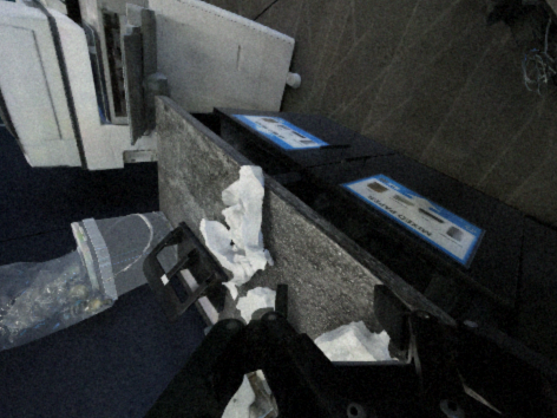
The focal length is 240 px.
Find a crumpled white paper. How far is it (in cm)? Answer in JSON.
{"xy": [250, 191], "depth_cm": 40.6}
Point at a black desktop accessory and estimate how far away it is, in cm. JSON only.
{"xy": [170, 305], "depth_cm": 60.7}
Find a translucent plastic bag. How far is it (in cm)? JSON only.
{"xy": [56, 292], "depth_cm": 64.2}
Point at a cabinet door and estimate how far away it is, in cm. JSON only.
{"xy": [471, 248], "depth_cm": 46.7}
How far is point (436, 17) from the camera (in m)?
0.877
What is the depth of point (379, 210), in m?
0.494
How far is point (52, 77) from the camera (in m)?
0.756
